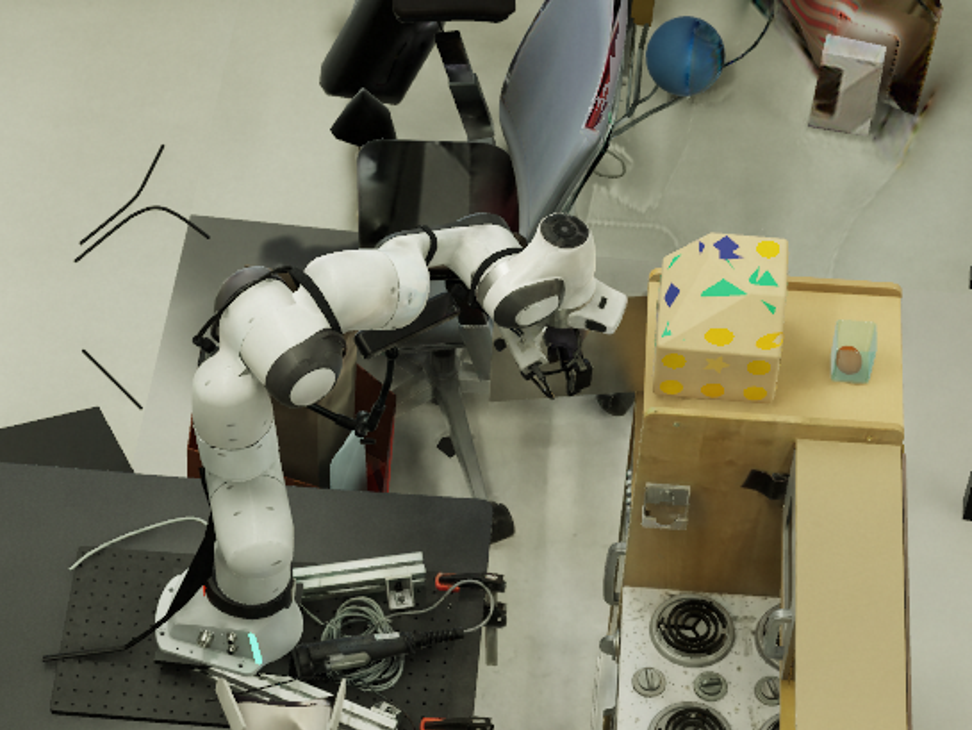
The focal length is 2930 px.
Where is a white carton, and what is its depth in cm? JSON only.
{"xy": [858, 88], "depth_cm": 592.4}
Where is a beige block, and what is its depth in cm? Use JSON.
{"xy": [698, 350], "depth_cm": 428.4}
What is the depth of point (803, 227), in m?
5.889
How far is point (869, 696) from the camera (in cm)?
409.1
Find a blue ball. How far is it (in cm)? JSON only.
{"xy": [683, 50], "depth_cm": 597.8}
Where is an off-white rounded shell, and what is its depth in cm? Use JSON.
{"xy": [270, 729], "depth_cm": 422.3}
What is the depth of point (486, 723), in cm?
435.8
